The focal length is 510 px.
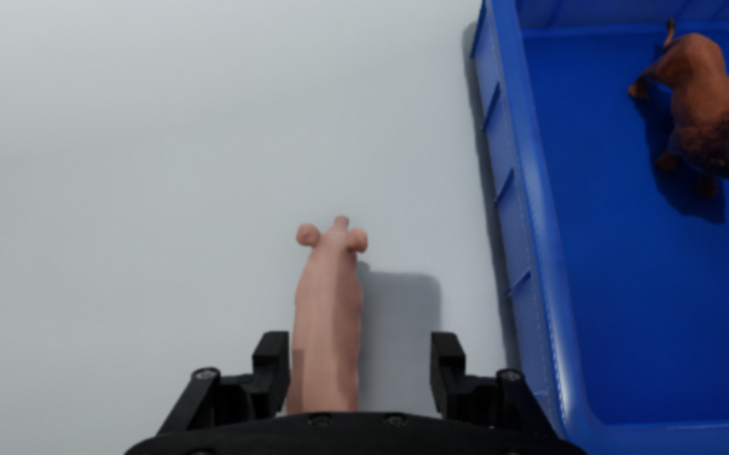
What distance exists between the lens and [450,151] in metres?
0.28

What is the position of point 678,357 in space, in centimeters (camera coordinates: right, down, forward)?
(14.7, 6.1, 24.0)

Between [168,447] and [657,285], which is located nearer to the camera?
[168,447]

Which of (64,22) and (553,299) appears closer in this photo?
(553,299)

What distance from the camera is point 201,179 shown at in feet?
0.92

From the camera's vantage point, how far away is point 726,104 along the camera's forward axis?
0.23 m

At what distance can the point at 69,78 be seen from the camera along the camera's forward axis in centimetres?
30.5

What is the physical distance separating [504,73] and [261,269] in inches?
5.85

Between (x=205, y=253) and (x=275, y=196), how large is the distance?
47 mm

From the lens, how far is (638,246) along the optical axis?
0.26 m

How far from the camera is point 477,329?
0.25 m

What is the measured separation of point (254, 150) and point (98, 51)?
122 millimetres

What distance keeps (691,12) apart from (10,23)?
412mm

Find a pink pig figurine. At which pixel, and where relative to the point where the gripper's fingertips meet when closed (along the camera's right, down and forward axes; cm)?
(336,347), offset (-0.9, 0.4, 3.7)

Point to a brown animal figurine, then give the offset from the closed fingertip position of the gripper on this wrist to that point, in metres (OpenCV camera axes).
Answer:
[702,145], offset (0.153, -0.080, 0.066)

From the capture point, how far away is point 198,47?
312mm

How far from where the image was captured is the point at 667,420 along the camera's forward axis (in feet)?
0.75

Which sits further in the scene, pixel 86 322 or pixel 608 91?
pixel 608 91

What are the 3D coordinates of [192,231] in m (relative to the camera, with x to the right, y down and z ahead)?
(-0.090, 0.002, 0.269)
